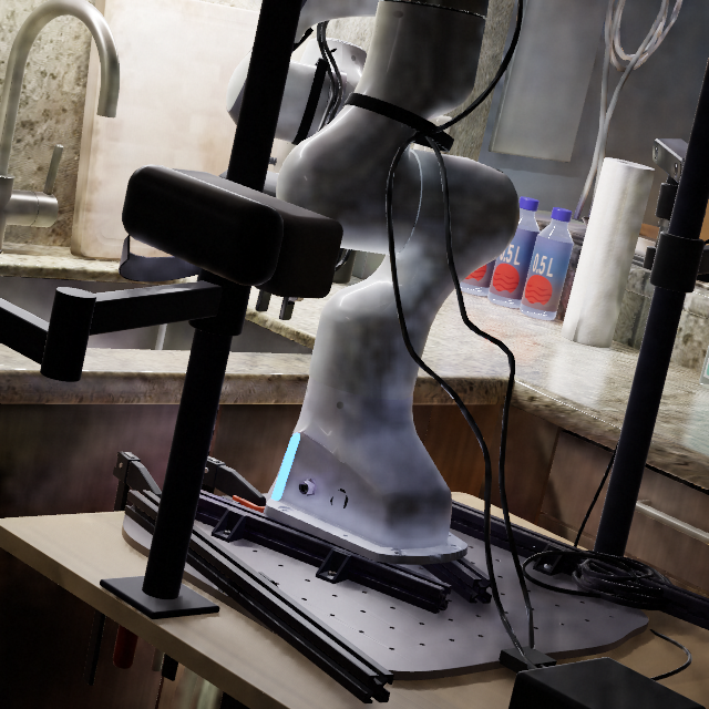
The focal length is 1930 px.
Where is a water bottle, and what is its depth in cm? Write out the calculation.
Location: (546, 270)
Edge pixels: (536, 318), (563, 208)
Apparent span = √((563 − 536)² + (318 − 208)²) = 113 px
Physical span ≈ 17.7 cm
Depth = focal length × physical span / apparent span = 1930 × 17.7 / 113 = 302.3 cm
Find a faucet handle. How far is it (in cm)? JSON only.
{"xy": [48, 197], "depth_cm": 261.8}
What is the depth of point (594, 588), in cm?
202.1
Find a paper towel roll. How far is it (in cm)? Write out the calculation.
Location: (588, 299)
Edge pixels: (584, 344), (630, 161)
Apparent span = √((630 − 584)² + (344 − 161)²) = 189 px
Physical span ≈ 28.0 cm
Depth = focal length × physical span / apparent span = 1930 × 28.0 / 189 = 285.9 cm
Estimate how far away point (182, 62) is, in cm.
272.9
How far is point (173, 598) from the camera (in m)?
1.762
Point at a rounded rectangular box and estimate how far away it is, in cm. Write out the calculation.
Location: (294, 255)
Edge pixels: (121, 220), (341, 244)
Apparent span = √((341 − 121)² + (244 − 220)²) = 221 px
Physical span ≈ 18.4 cm
Depth = focal length × physical span / apparent span = 1930 × 18.4 / 221 = 160.7 cm
